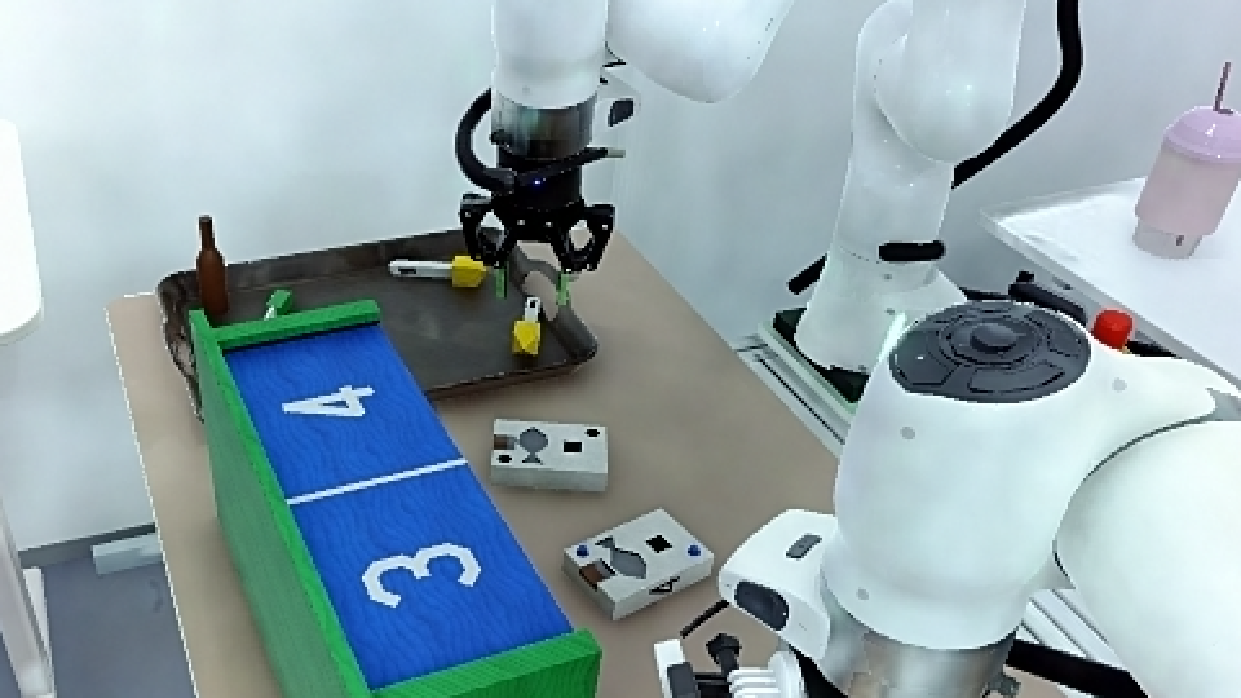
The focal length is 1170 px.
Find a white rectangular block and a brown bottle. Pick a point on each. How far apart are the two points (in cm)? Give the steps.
White rectangular block: at (575, 466), depth ≈ 100.6 cm
Brown bottle: at (210, 267), depth ≈ 117.2 cm
Offset in the image plane ≈ 40.3 cm
Depth offset = 117.2 − 100.6 = 16.6 cm
Total distance = √(offset in the image plane² + depth offset²) = √(40.3² + 16.6²) = 43.6 cm
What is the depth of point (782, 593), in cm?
55.0
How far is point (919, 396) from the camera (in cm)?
44.4
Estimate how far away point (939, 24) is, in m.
1.109
